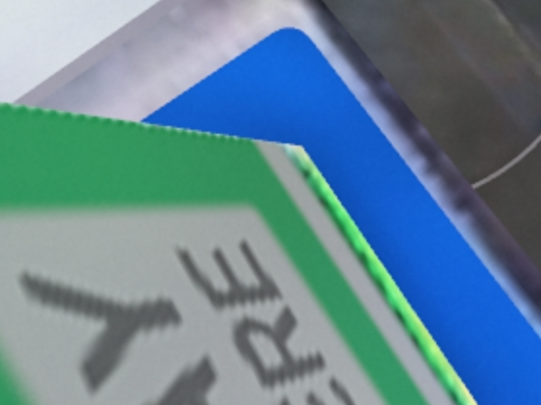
The scene depth at the spot at pixel [303, 218] is 146 mm.
Measured from the camera, the spot at pixel [121, 138] is 117 mm away.
From the look of it, the spot at pixel [132, 128] is 121 mm from the camera.
The distance between the camera and the spot at pixel [187, 328] comes out to 108 mm.
The estimated depth of the spot at pixel [99, 157] from the camera is 112 mm.
The camera is separated from the spot at pixel [344, 347] by 135 mm.
